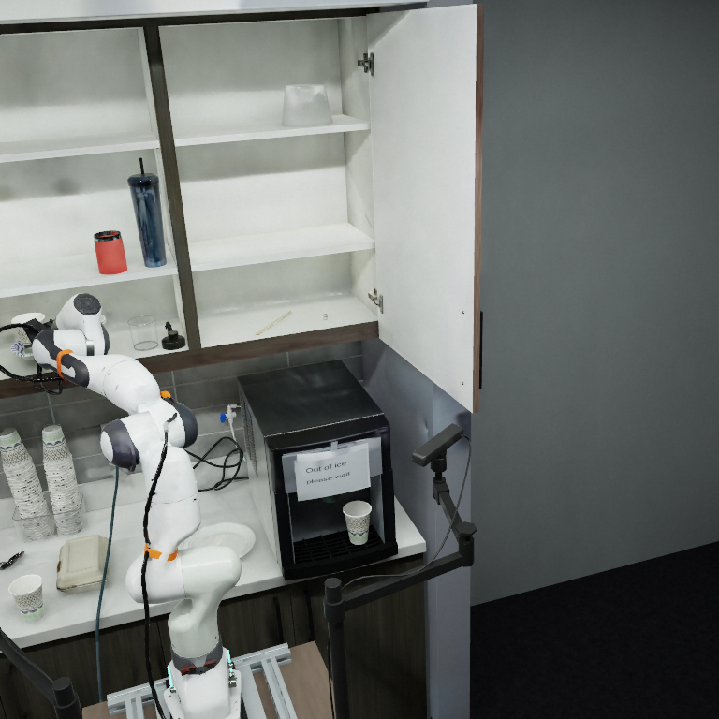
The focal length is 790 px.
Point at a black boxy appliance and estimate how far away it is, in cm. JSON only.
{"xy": [321, 413], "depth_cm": 237.9}
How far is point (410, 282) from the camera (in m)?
2.197
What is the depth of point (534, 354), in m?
3.115
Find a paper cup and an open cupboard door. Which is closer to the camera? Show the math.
Paper cup: pixel (33, 601), depth ≈ 221.0 cm
Open cupboard door: pixel (426, 153), depth ≈ 196.0 cm
Comparison: 196.0 < 221.0
Closer to the camera: open cupboard door
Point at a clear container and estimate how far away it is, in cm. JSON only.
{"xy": [145, 330], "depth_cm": 231.9}
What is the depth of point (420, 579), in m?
1.609
